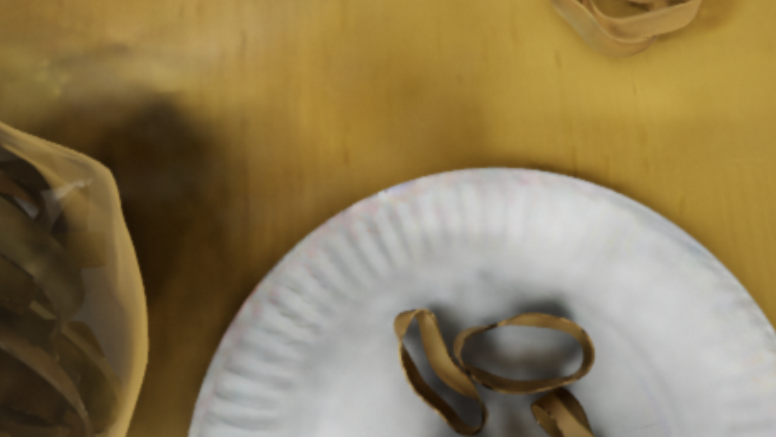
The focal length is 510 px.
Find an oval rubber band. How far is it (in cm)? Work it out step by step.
Location: (494, 382)
Endpoints: (463, 369), (591, 337)
Span in pixels = sqrt((591 - 463)^2 + (369 - 337)^2) = 132 px
Actual span: about 4.7 cm
Depth = focal length * actual span / span in pixels = 510 * 4.7 / 132 = 18.2 cm
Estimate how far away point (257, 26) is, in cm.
22.7
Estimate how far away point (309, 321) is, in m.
0.196
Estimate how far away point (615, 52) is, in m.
0.220
